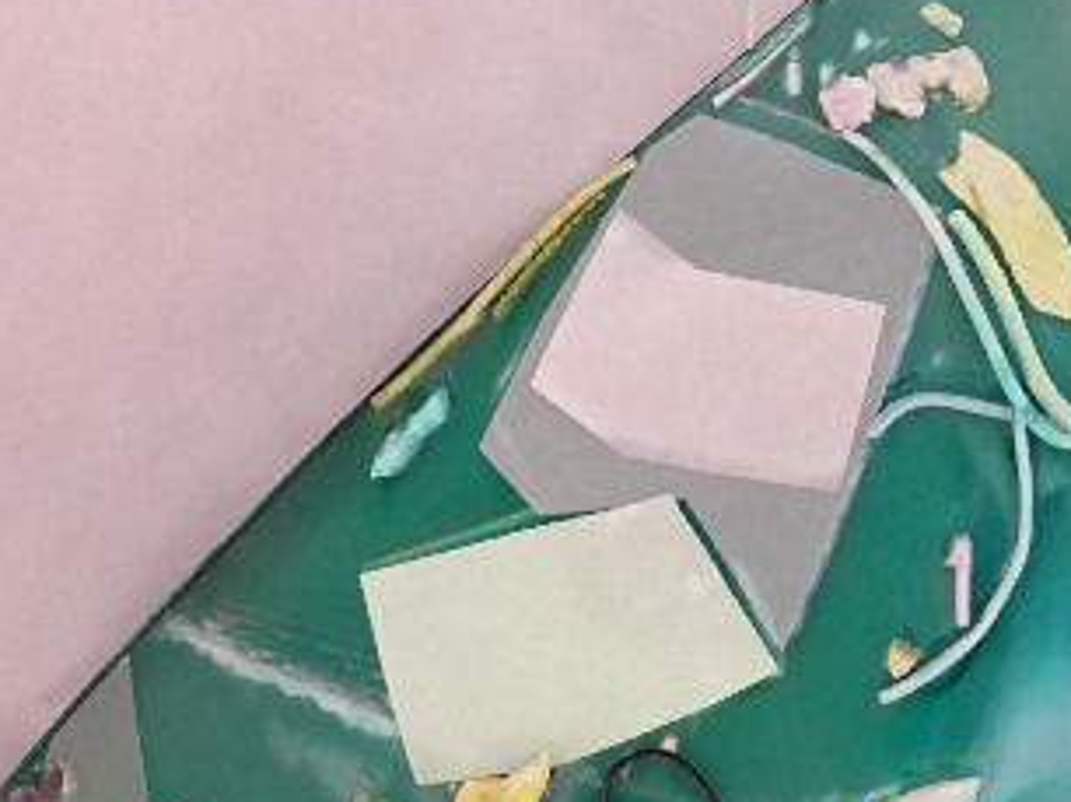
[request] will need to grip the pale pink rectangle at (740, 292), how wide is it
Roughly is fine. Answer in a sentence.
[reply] That'd be about 22 centimetres.
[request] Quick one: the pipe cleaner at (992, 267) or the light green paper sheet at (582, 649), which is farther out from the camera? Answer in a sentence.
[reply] The pipe cleaner is further away.
